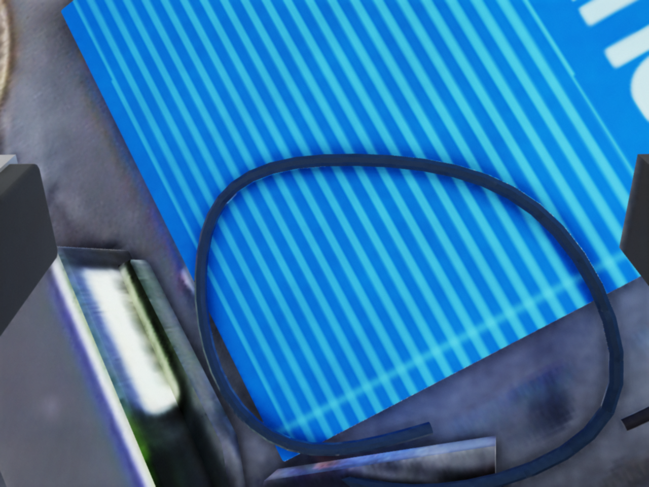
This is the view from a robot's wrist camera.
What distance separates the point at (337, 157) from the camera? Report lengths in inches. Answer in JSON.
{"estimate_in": 8.4}
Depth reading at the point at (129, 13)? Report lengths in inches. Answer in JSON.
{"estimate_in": 9.5}
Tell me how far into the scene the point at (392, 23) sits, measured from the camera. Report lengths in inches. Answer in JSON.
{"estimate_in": 8.4}
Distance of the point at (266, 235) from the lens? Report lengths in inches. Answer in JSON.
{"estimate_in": 8.9}
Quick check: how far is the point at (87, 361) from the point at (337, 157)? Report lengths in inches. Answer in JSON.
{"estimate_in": 3.9}
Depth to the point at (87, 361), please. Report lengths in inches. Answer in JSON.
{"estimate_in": 8.5}
